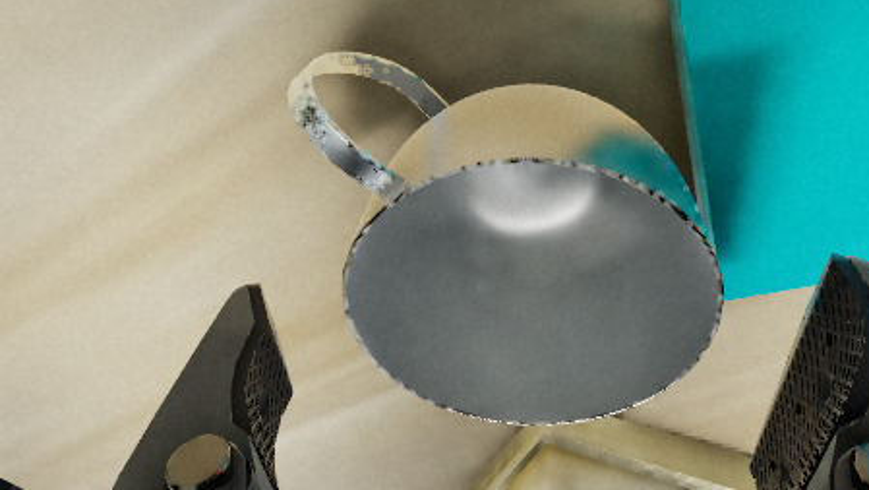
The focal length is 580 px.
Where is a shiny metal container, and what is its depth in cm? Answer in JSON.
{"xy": [600, 266], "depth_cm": 17.1}
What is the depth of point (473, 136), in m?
0.110
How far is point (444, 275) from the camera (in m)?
0.169
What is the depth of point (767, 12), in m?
0.123
